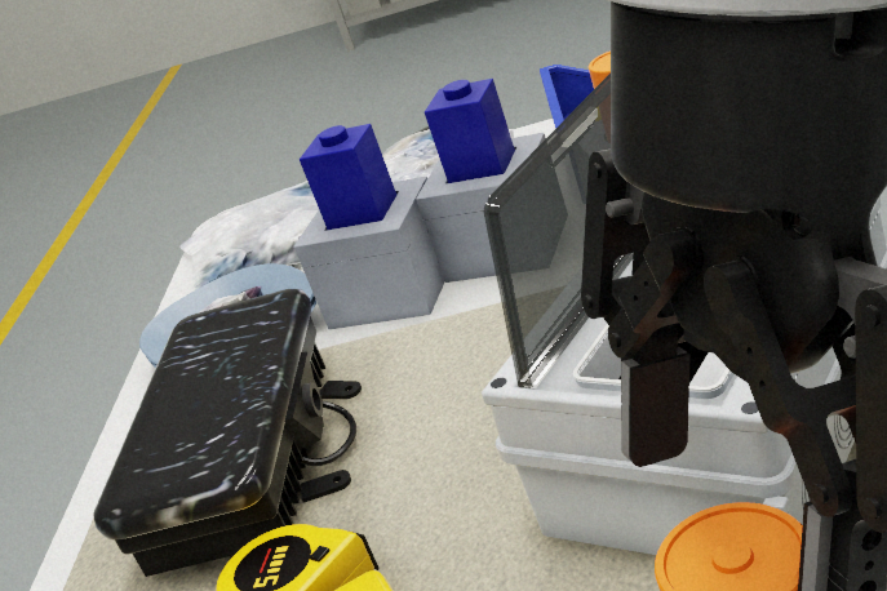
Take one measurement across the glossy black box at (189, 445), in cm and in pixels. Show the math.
Real size ≈ 14.2 cm
Opposite edges: (103, 489), (320, 380)
Size in the image = √((320 - 103)² + (489 - 380)²) = 243 px
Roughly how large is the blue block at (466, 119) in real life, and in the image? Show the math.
Real size ≈ 8.0 cm
Opposite edges: (454, 81), (484, 177)
Size in the image = √((484 - 454)² + (177 - 81)²) = 101 px
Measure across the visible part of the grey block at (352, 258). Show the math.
Real size ≈ 10.6 cm
Opposite edges: (302, 267), (432, 244)
Size in the image = √((432 - 302)² + (267 - 244)²) = 132 px
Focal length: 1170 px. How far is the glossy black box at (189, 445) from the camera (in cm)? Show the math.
Distance = focal length · real size / size in the image = 1170 · 14.2 / 243 = 68.4 cm
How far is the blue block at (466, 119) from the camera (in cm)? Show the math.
Distance = focal length · real size / size in the image = 1170 · 8.0 / 101 = 92.7 cm
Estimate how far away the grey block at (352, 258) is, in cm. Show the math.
Distance = focal length · real size / size in the image = 1170 · 10.6 / 132 = 94.0 cm
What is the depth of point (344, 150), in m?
0.897
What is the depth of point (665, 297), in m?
0.338
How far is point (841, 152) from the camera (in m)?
0.274
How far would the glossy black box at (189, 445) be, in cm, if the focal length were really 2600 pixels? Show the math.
Distance = focal length · real size / size in the image = 2600 · 14.2 / 243 = 151.9 cm
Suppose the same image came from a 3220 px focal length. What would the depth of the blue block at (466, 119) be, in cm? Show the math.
Distance = focal length · real size / size in the image = 3220 · 8.0 / 101 = 255.0 cm
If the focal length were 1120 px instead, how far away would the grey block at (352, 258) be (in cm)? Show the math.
Distance = focal length · real size / size in the image = 1120 · 10.6 / 132 = 89.9 cm
